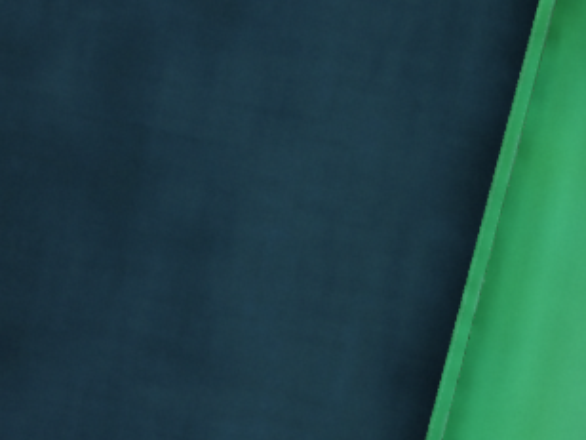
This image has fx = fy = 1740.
What distance separates the point at [529, 261] from the camera?
Answer:
I'd estimate 22.6 cm.
In this image, is the point at [451, 364] over 40 cm away from the camera?
Answer:
No
Please give distance of the point at [478, 296] from the point at [537, 292].
Answer:
Looks like 0.8 cm.
What depth would a depth sensor at the camera report for the point at [472, 378]?
Answer:
About 22.6 cm from the camera.
Tell me the distance from the viewpoint to the point at [480, 355].
Answer:
Depth: 22.6 cm.
What's the camera's distance to the point at [468, 322]?
Answer:
I'd estimate 22.5 cm.
